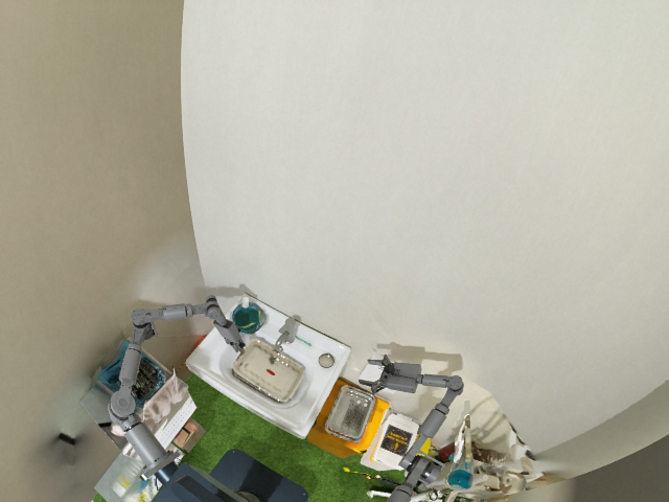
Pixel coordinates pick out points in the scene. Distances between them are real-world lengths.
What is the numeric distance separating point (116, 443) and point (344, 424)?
3.597 ft

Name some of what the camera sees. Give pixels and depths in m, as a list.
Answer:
- metal tray (342, 403): 1.426 m
- grey tap (290, 324): 1.254 m
- orange box (319, 424): 1.327 m

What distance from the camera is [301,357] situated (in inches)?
52.12

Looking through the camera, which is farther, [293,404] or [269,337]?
[269,337]

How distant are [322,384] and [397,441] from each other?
2.157ft

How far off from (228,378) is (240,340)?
20.4 centimetres

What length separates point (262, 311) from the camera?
1389 mm

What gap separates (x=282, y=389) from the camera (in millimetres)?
1219

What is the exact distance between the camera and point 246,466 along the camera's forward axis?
1264mm

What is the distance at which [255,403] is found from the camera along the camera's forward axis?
1082 mm

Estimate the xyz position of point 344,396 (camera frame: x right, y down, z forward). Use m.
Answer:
(0.054, 0.788, 1.455)

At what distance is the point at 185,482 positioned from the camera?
40.4cm

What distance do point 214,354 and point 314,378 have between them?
472 mm

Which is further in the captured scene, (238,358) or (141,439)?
(238,358)

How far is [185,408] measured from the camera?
1.146 meters

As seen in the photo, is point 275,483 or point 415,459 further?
point 275,483

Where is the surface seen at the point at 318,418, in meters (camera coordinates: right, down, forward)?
(-0.084, 0.866, 1.347)

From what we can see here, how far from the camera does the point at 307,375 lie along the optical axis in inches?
51.01
